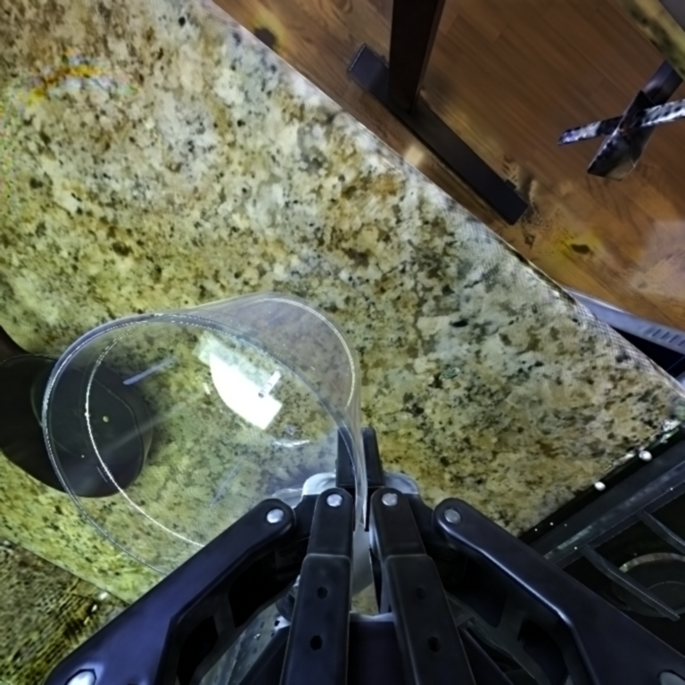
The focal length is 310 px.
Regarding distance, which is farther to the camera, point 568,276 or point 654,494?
point 568,276

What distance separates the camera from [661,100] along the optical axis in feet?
0.86

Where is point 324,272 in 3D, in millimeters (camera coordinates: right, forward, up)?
(-15, 246, 56)

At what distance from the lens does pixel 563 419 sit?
26.7 cm

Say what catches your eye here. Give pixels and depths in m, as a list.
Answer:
- stove grate (631,495): 0.261 m

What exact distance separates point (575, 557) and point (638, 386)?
172mm

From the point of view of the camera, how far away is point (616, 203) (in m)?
0.98

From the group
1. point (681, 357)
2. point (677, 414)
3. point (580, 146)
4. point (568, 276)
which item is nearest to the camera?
point (677, 414)

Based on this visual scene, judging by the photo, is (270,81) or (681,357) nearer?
(270,81)

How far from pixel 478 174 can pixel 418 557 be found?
1.07 m

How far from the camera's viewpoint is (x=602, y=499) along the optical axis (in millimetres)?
277

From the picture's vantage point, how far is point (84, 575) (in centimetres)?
41.7

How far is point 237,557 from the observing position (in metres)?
0.08

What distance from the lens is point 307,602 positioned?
0.07 meters

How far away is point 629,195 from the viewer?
3.178ft

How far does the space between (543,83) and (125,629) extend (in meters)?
1.33

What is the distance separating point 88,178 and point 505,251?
0.33 m

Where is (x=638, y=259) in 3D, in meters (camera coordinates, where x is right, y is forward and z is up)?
(0.990, 1.025, 0.279)
